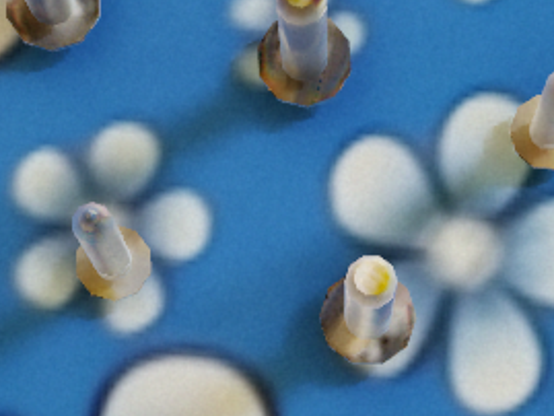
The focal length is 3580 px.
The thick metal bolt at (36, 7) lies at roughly 419mm from the camera.
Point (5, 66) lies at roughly 433mm from the camera.
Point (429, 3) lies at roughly 433mm from the camera.
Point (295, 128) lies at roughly 431mm from the camera.
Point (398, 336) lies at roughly 424mm from the camera.
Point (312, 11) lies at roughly 387mm from the camera.
